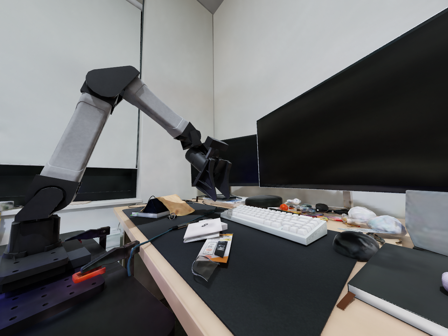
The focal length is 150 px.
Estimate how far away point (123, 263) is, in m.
0.825
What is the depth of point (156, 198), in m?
0.637
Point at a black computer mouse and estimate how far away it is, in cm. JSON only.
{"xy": [350, 240], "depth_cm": 28.5}
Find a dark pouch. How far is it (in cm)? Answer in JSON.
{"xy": [154, 207], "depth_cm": 59.6}
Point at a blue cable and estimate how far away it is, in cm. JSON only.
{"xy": [128, 274], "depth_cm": 28.2}
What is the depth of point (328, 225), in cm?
47.7
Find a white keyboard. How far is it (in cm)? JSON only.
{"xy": [298, 233], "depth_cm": 34.0}
